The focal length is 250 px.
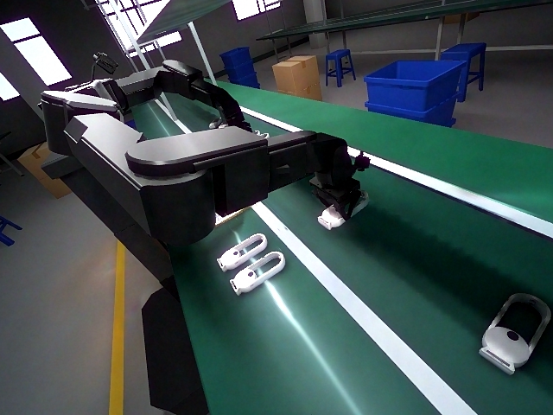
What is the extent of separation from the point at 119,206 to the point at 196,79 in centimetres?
60.1

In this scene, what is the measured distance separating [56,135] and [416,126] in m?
1.082

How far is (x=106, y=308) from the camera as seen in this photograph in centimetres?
171.1

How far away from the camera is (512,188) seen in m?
0.604

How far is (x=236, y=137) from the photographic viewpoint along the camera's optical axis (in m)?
0.336

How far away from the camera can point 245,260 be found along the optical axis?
66.1cm

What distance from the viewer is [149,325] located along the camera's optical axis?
121.8cm

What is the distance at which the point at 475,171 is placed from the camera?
68.2 cm

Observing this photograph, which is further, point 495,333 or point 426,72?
point 426,72

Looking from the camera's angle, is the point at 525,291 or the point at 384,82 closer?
the point at 525,291

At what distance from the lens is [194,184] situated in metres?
0.273

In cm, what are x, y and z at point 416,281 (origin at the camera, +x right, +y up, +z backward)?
(28.8, -15.2, -50.4)

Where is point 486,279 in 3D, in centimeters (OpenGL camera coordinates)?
(40.6, -13.9, -46.8)

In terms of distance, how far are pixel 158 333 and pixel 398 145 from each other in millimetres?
1312

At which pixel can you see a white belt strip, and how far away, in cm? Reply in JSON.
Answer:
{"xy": [420, 377], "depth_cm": 37.9}

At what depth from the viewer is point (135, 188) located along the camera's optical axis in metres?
0.256

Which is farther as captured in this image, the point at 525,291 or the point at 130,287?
the point at 130,287

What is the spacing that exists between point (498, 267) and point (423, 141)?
1.727 ft
